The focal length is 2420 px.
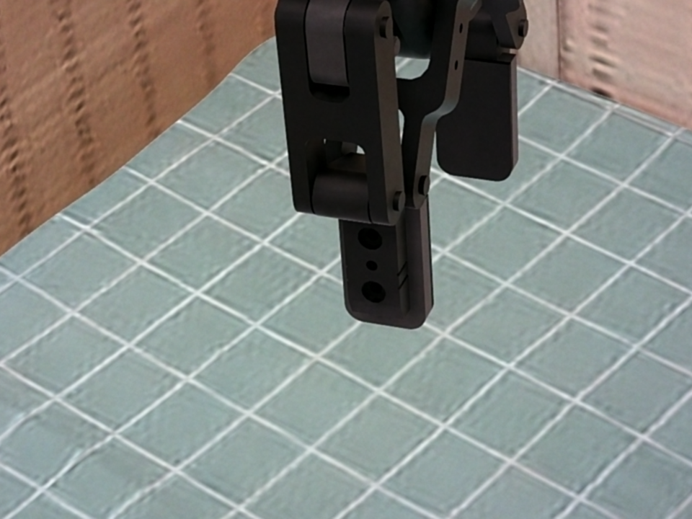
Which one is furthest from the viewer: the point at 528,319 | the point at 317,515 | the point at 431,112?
the point at 528,319

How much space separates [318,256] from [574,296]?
0.131m

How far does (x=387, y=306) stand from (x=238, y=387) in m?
0.530

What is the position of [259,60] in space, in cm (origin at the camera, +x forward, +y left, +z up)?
(134.3, 4.8, 11.0)

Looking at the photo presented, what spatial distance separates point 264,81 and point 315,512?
336mm

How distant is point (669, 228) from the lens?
3.941 ft

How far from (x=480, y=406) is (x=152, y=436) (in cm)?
15.1

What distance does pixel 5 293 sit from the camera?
1.201 metres

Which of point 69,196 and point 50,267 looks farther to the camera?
point 69,196

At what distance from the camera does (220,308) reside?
117.9 centimetres

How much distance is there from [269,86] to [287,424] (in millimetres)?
272

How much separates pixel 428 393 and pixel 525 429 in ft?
0.169

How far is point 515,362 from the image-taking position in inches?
44.58

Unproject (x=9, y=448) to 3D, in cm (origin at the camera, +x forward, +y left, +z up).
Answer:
(111.3, 15.5, -8.7)

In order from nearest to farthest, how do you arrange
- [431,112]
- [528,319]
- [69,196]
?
[431,112] < [528,319] < [69,196]

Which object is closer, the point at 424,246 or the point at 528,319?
the point at 424,246

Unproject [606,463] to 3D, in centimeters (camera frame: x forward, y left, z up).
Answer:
(107.6, -11.6, -9.1)

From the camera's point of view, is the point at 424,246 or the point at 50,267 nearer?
the point at 424,246

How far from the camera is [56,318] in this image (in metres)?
1.183

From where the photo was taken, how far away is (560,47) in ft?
4.349

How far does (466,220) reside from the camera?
47.97 inches

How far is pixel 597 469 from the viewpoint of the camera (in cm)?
107.3

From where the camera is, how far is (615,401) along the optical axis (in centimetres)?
110.7
